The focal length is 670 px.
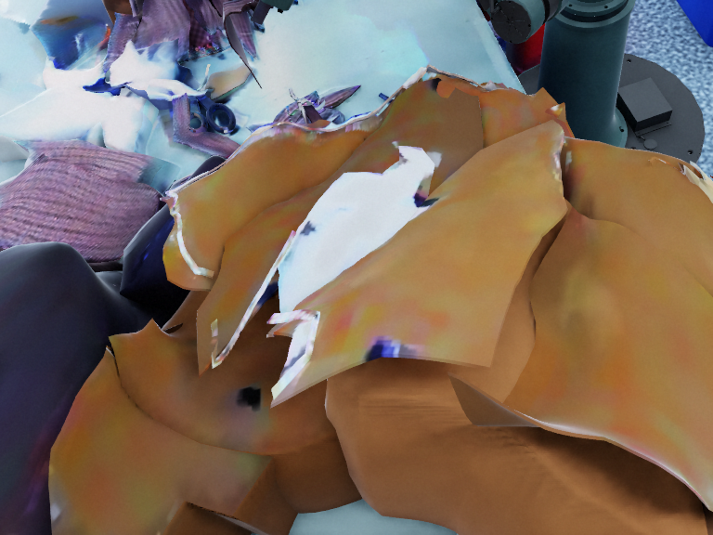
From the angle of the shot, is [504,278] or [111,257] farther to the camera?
[111,257]

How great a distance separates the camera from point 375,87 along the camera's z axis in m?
1.16

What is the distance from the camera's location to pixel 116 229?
3.475ft

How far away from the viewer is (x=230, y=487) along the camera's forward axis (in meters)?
0.70

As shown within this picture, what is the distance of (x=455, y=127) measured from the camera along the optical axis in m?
0.85

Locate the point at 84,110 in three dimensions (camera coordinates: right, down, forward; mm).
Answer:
(-478, -277, 1184)

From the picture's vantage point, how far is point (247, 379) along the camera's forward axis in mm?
778

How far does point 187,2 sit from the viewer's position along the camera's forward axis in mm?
1229

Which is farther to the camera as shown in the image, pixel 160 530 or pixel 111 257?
pixel 111 257

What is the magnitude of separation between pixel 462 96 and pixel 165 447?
1.821ft

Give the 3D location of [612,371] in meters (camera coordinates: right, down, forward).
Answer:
(0.235, 0.095, 0.619)

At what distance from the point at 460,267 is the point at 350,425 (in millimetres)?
193

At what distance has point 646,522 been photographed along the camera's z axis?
0.55 meters

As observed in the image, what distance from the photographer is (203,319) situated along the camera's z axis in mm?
766

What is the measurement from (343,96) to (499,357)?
66.7cm

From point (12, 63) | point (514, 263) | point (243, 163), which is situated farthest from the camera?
point (12, 63)

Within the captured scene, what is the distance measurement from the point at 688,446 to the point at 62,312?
0.66 meters
